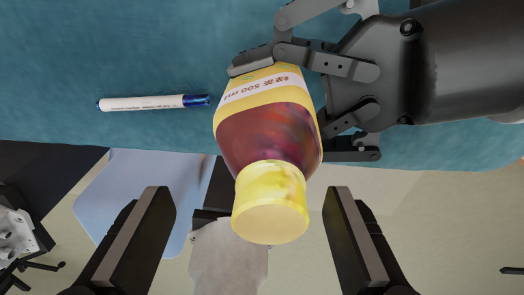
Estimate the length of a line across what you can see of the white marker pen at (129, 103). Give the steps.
Real span ≈ 11.4 cm
Opposite edges: (95, 105), (182, 101)
Span in the image = sqrt((182 - 95)^2 + (105 - 101)^2) = 87 px
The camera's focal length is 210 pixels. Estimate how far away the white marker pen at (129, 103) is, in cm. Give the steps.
Distance = focal length * real span / span in the image = 210 * 11.4 / 87 = 27.5 cm
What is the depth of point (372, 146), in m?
0.181
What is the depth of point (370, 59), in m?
0.135
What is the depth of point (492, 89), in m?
0.110
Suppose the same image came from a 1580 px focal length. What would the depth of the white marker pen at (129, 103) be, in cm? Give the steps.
Distance = focal length * real span / span in the image = 1580 * 11.4 / 87 = 207.0 cm
